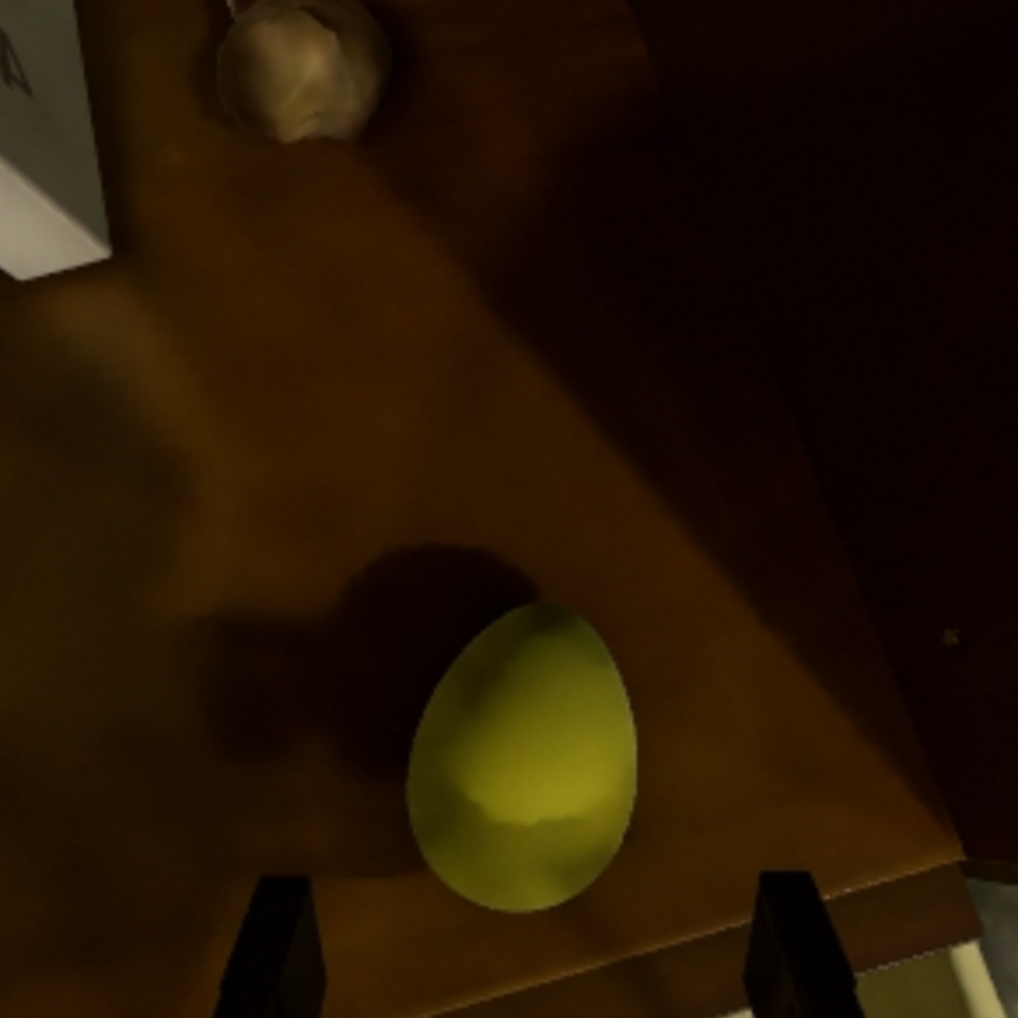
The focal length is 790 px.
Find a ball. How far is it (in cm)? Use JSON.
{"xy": [526, 785], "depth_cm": 11.1}
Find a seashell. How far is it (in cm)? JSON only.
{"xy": [281, 8], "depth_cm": 16.0}
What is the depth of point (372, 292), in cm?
17.7
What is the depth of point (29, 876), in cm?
14.4
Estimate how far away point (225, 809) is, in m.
0.15
